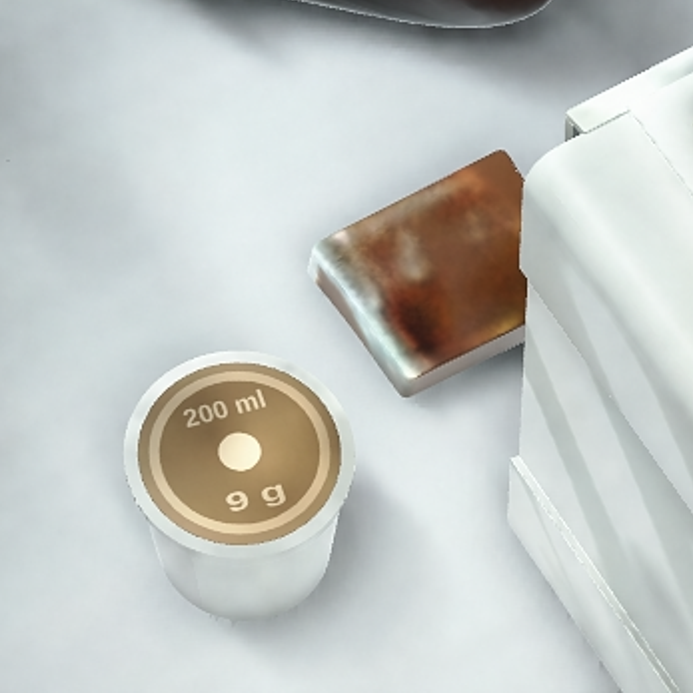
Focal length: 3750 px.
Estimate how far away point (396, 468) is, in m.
0.789
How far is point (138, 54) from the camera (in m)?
0.846
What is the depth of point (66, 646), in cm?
76.7
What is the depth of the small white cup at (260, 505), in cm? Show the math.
Actual size ≈ 5.6 cm
Endpoints: (199, 357), (300, 602)
Apparent size = sqrt((300 - 199)^2 + (602 - 357)^2) = 265 px
Depth = focal length * actual size / apparent size = 3750 * 5.6 / 265 = 79.2 cm
